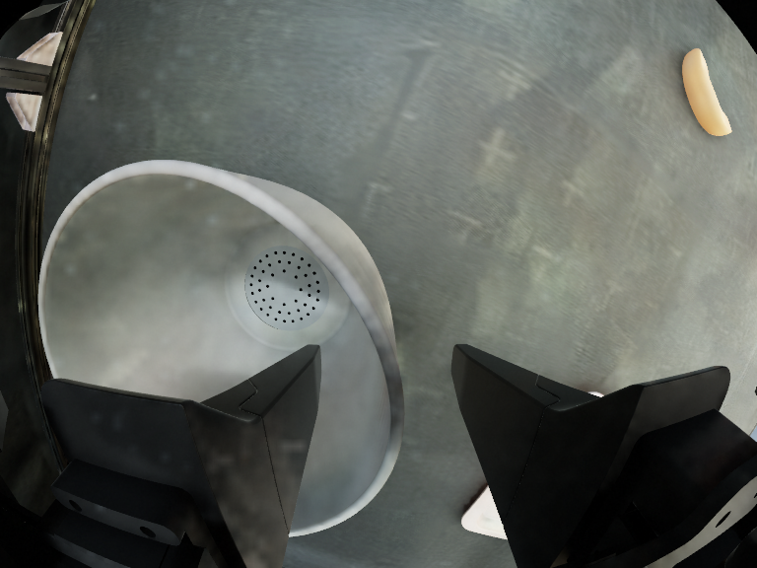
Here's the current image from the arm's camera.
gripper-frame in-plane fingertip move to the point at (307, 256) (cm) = 3.6 to the left, then 1.9 up
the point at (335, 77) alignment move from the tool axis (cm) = 2.1 to the left, then 11.2 up
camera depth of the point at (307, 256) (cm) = 17.7
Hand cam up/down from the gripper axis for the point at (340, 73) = up
